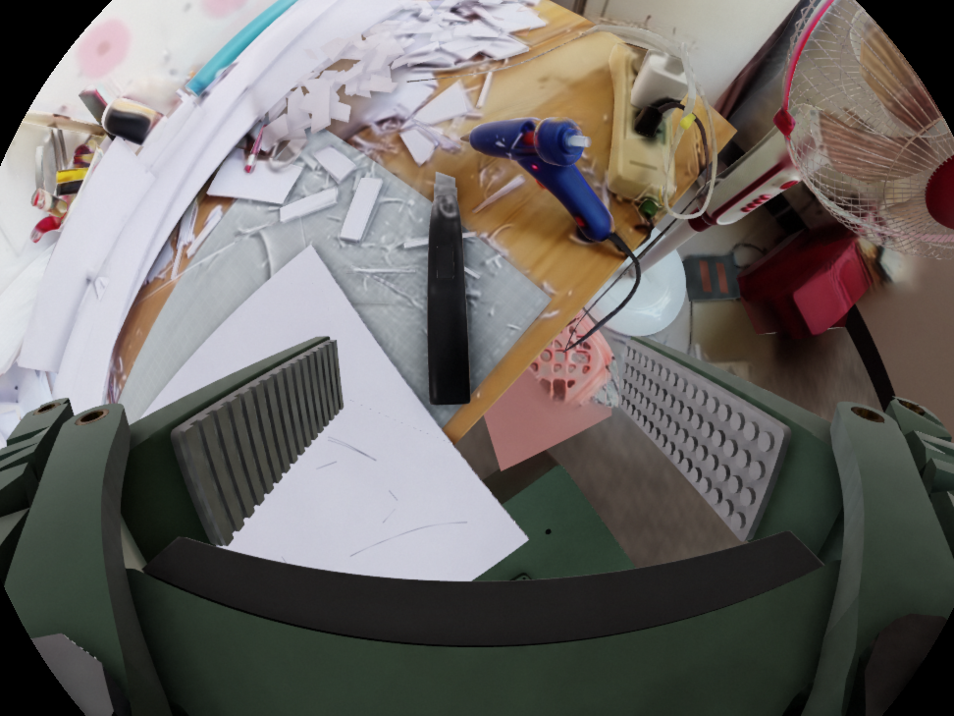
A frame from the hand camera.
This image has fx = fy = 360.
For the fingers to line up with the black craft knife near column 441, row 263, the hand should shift 3 centimeters to the left.
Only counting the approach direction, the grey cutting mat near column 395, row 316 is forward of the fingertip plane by 15 centimeters.
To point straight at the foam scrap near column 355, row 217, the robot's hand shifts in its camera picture up.
